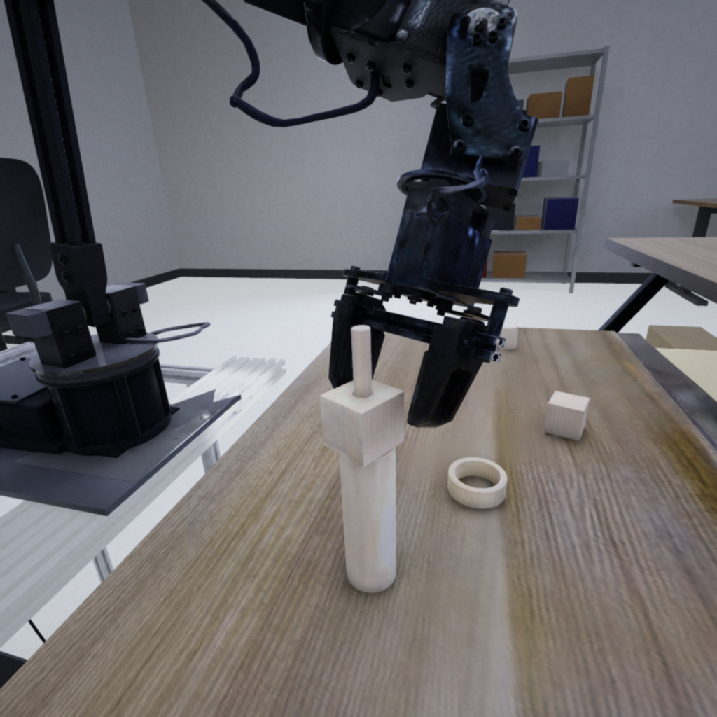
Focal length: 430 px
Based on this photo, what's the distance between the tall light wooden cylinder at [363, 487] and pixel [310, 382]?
303 mm
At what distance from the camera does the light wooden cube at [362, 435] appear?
197 mm
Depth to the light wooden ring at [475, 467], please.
333 mm
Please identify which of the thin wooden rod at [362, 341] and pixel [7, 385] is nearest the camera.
the thin wooden rod at [362, 341]
